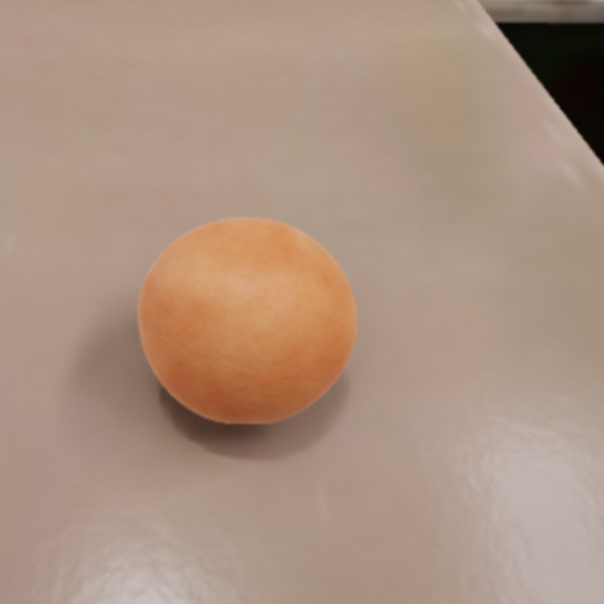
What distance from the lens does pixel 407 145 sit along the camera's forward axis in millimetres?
348

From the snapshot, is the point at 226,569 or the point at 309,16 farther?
the point at 309,16

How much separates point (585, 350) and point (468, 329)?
51 millimetres

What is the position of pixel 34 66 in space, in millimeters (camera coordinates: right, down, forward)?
(-201, -178, 353)

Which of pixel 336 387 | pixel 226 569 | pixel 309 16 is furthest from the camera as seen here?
pixel 309 16

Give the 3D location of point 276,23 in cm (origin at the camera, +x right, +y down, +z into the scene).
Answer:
(-2.4, -23.5, 43.2)

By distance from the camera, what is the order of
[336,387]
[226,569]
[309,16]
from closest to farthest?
1. [226,569]
2. [336,387]
3. [309,16]

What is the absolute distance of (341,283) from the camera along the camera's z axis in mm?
185

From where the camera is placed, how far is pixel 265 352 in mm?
161

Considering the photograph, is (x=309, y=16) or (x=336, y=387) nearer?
(x=336, y=387)

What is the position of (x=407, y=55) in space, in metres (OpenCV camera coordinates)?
(0.077, -0.193, 0.421)

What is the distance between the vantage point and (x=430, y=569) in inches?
7.76

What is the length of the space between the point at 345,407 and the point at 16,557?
0.14m

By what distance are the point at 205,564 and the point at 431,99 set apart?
333 millimetres

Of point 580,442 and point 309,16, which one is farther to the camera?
point 309,16

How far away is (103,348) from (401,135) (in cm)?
23.9

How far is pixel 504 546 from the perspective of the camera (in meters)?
0.21

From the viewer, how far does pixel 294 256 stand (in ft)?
0.56

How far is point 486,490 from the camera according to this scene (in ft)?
0.72

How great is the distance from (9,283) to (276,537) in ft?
0.56

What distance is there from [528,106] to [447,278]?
0.607 feet

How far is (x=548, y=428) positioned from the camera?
240 millimetres

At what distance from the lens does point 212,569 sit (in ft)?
0.60
